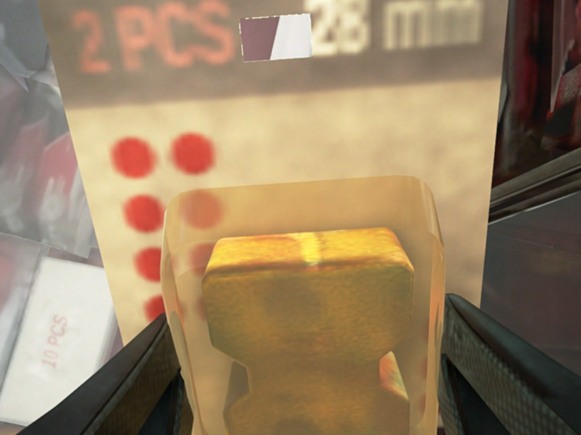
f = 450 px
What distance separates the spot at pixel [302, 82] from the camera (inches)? Maybe 3.6 in.
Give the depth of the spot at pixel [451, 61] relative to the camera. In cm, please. It's 9.1 cm away.
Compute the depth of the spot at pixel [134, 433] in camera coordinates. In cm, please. The depth is 6.9 cm.
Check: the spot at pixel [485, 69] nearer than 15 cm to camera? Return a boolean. True
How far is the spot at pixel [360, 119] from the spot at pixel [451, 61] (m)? Somewhere around 0.021 m.
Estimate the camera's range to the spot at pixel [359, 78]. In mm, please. Depth: 92 mm.
